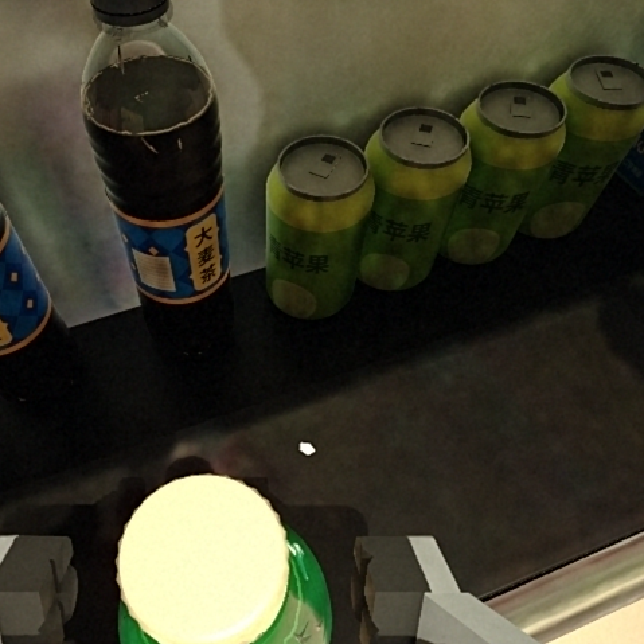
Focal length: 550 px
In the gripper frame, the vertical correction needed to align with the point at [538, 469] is 4.3 inches down.
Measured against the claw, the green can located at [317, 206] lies right.
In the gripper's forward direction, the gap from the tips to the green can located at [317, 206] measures 9.4 inches.
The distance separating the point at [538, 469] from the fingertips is 11.9 inches.
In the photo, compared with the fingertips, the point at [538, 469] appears higher.
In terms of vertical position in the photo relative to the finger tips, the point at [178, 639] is further down.
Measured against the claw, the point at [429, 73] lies right.
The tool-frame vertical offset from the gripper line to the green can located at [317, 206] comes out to 1.9 inches up.
